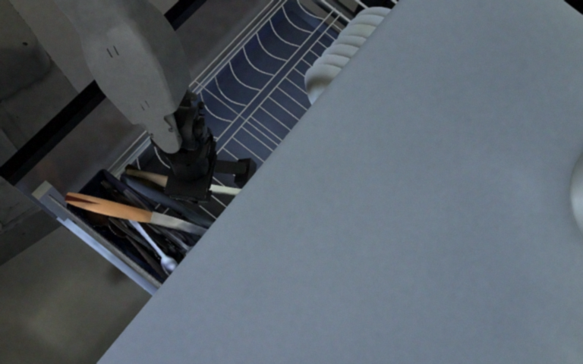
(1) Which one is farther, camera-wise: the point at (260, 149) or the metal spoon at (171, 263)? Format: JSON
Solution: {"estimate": "point at (260, 149)"}
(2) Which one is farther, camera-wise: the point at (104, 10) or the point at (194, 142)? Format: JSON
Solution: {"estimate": "point at (194, 142)"}
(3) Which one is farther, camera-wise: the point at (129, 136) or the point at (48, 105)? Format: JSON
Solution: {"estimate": "point at (48, 105)"}
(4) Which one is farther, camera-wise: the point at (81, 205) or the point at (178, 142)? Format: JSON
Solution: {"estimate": "point at (81, 205)"}
